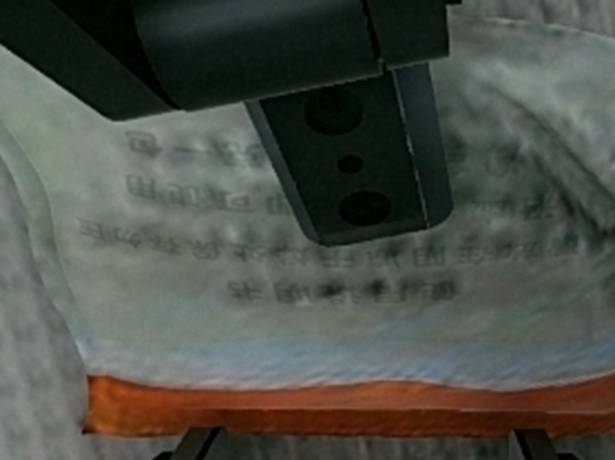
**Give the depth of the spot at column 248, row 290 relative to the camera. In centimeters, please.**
11.3

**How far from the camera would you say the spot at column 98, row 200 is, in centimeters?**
11.3

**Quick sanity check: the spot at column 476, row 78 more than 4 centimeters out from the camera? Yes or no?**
Yes

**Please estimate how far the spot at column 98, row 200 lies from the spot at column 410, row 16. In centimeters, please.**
8.6

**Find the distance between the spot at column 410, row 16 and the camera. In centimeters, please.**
3.7

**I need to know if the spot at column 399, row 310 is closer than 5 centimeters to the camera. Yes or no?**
No

